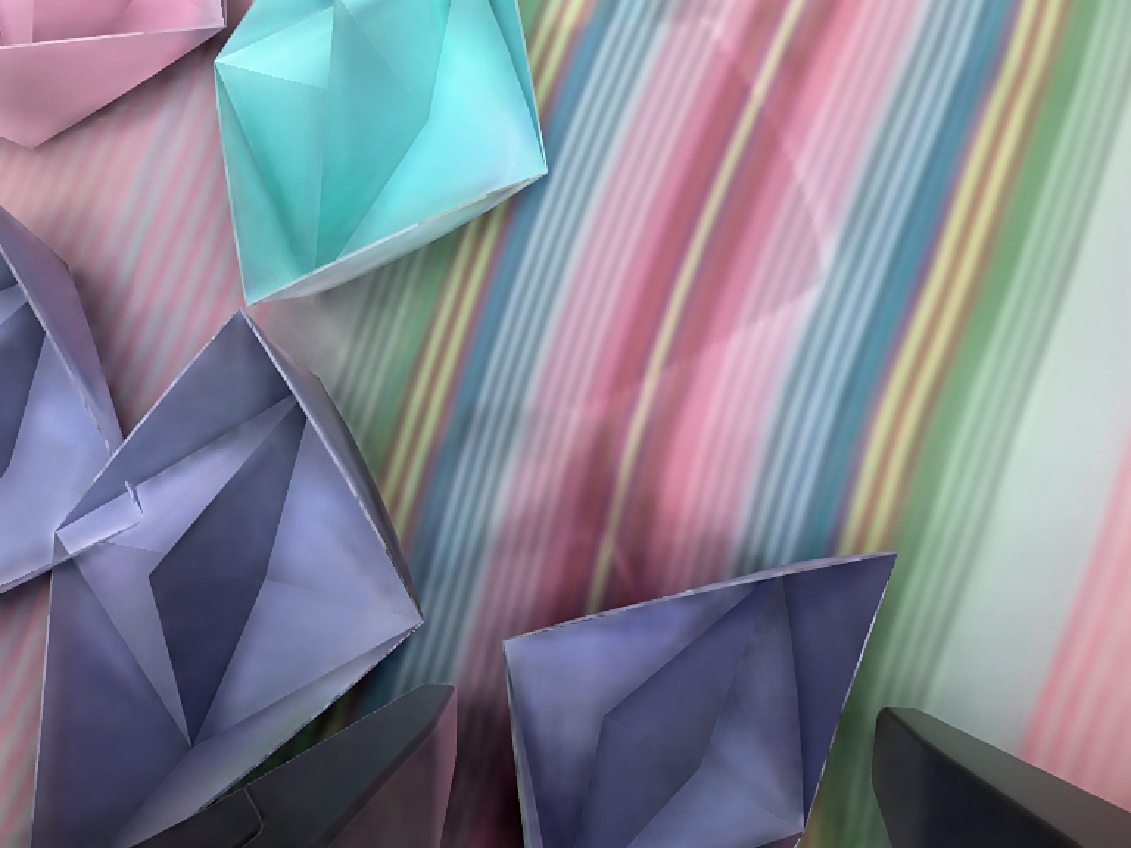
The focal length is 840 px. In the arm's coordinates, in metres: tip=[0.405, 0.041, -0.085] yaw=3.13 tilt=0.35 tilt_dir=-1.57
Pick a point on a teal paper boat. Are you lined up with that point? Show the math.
Teal paper boat: at (360, 96)
Going straight down, the gripper lands at: (655, 722)
Gap right in the image: about -0.042 m
Gap up in the image: about 0.078 m
Image right, in the arm's axes = (cos(yaw), sin(yaw)) = (cos(3.13), sin(3.13)) = (-1.000, 0.012)
Image up, in the arm's axes = (-sin(yaw), cos(yaw)) = (-0.012, -1.000)
Move = gap right * image right + gap up * image up = -0.042 * (-1.000, 0.012) + 0.078 * (-0.012, -1.000) = (0.041, -0.079) m
New position = tip + move = (0.405, 0.041) + (0.041, -0.079) = (0.446, -0.038) m
Length of the move = sqrt(0.041^2 + (-0.079)^2) = 0.089 m
Lined up (within 0.02 m)? 0.089 >= 0.02, so no
